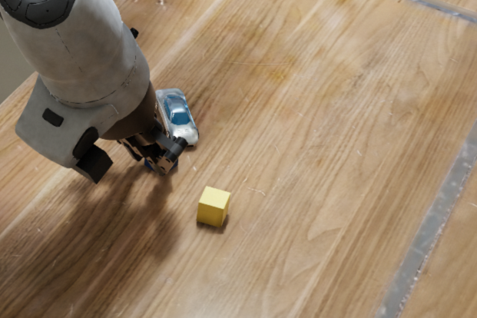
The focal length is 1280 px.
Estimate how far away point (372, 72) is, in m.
1.48
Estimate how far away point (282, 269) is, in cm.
122.8
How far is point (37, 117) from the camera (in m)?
1.12
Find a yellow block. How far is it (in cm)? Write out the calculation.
Position in the image: (210, 207)
Edge pixels: (208, 224), (218, 189)
Size in the image = √((218 - 208)² + (224 - 189)²) = 36 px
Actual size ≈ 3.5 cm
Depth = focal length · actual size / size in the image = 1280 · 3.5 / 36 = 124.4 cm
